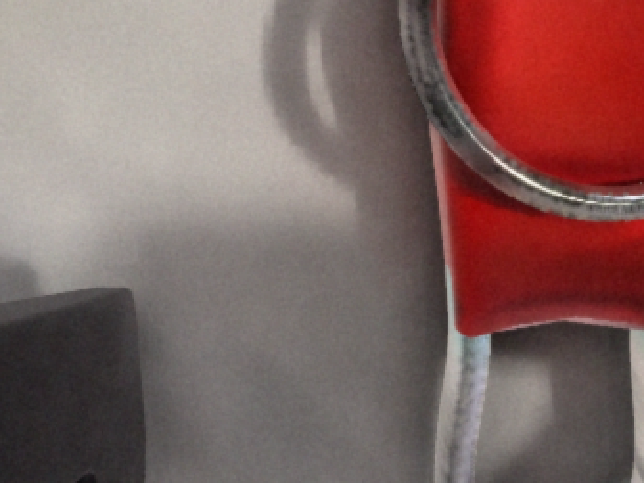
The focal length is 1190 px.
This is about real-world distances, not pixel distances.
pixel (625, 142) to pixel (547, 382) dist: 1 in
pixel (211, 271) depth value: 4 in
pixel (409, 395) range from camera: 4 in
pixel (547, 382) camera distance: 4 in
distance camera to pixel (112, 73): 4 in
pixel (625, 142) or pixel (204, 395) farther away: Pixel (204, 395)
